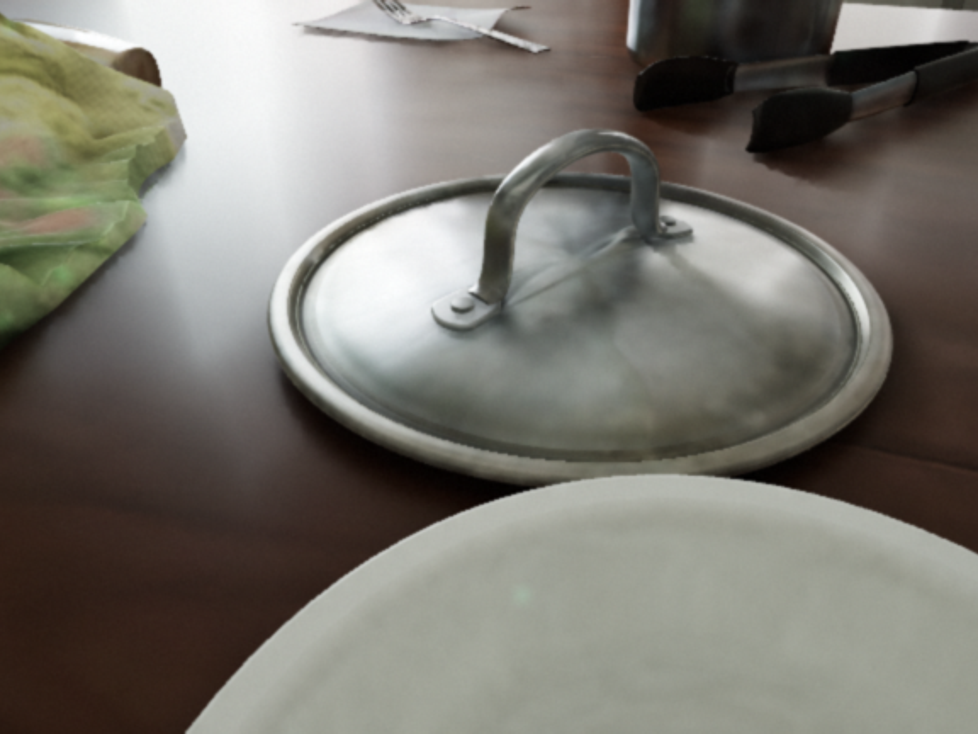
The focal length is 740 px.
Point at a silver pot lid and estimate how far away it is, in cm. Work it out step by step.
Position in the image: (573, 269)
Endpoints: (266, 322), (877, 293)
Span in pixels = sqrt((877 - 266)^2 + (322 - 293)^2) = 612 px
Real span ≈ 18.7 cm
Distance from the camera = focal length * real span / span in pixels = 740 * 18.7 / 612 = 22.6 cm
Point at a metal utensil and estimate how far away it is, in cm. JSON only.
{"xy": [404, 16], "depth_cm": 63.5}
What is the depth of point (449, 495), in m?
0.168
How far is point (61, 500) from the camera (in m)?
0.165
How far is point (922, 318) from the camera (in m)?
0.236
